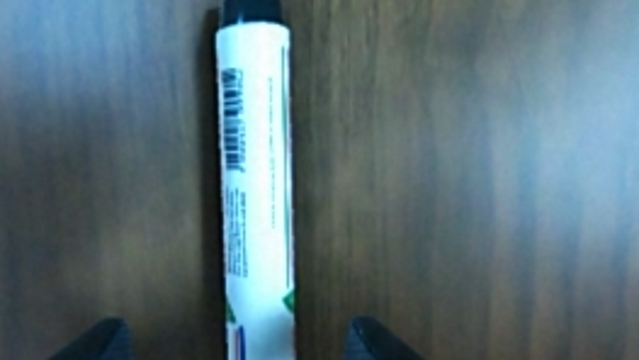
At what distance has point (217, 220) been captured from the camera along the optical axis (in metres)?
0.11

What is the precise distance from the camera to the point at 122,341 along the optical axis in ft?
0.26

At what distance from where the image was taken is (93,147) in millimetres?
108

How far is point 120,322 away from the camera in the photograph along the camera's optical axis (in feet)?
0.26

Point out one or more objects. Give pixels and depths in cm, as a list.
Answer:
- white marker [251,91]: 9.2 cm

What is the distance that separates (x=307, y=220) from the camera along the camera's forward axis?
0.11m

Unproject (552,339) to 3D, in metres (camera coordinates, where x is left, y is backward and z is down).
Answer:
(-0.049, -0.115, 0.036)

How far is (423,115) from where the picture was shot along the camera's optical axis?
110mm

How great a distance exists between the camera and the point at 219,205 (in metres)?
0.11

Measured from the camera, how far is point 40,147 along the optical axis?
0.11m

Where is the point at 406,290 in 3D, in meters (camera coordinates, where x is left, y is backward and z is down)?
(-0.017, -0.114, 0.027)

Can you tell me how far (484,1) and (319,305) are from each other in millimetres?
78
